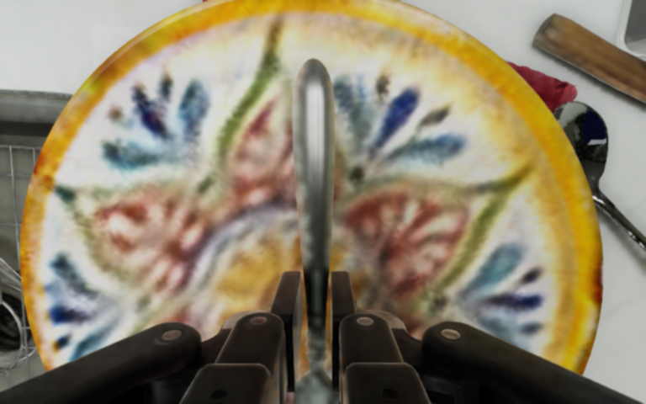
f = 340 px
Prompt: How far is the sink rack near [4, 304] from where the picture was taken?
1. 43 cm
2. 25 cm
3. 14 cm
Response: 1

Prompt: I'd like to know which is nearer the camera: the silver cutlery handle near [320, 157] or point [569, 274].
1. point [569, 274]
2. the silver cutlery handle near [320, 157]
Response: 2

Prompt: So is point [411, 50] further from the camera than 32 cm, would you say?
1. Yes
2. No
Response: 2

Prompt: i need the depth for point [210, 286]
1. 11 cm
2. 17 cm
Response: 2

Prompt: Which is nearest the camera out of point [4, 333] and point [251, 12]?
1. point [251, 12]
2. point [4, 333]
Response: 1

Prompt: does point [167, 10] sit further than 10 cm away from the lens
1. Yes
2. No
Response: 1

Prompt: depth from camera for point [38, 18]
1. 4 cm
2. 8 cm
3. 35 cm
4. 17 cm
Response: 4

